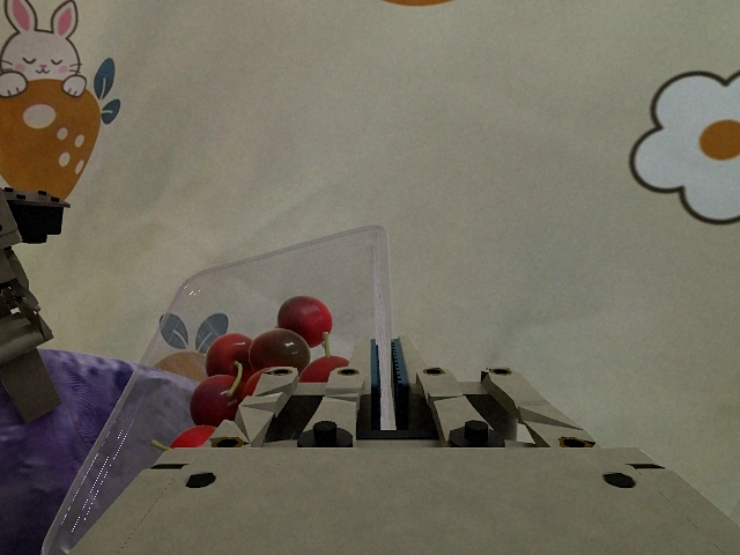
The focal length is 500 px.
The nearer to the camera, of the spot at pixel (x=63, y=402) and the spot at pixel (x=205, y=494), is the spot at pixel (x=205, y=494).
The real-world distance between the spot at pixel (x=298, y=487) and the spot at pixel (x=219, y=402) is approximately 0.178 m.
From the viewpoint of this photo, the spot at pixel (x=298, y=487) is 0.071 m away.
From the camera's viewpoint, the closer of the spot at pixel (x=10, y=252) and the spot at pixel (x=508, y=457) is the spot at pixel (x=508, y=457).
The camera sees the spot at pixel (x=219, y=402) at a depth of 0.235 m.
